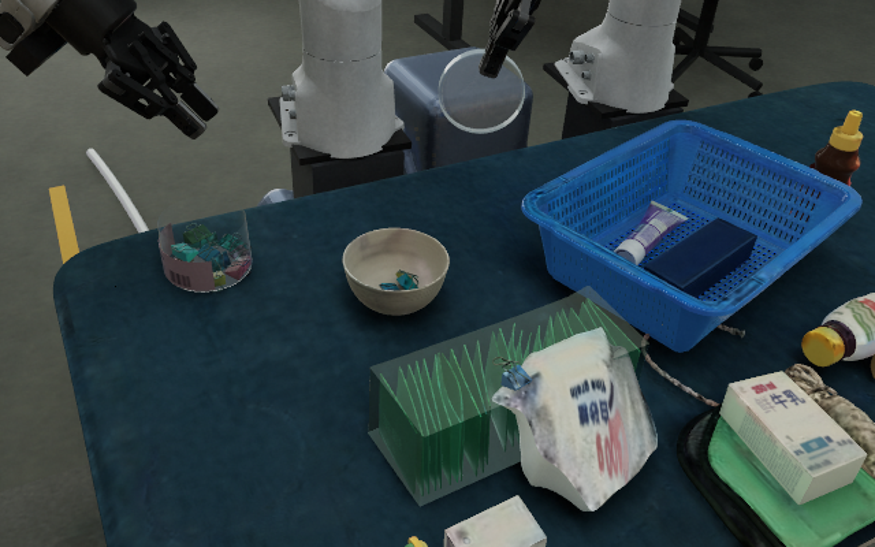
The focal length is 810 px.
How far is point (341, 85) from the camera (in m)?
1.12
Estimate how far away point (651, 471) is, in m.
0.76
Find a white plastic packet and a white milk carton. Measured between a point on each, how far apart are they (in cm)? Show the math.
White plastic packet: at (602, 424), depth ≈ 70.7 cm
White milk carton: at (799, 439), depth ≈ 70.9 cm
Offset across the image ≈ 17.3 cm
Depth offset = 70.9 - 70.7 = 0.2 cm
Straight-line distance = √(offset across the image² + depth offset²) = √(17.3² + 0.2²) = 17.3 cm
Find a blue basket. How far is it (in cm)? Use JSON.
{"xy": [569, 233], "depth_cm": 87.8}
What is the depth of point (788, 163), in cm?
102.1
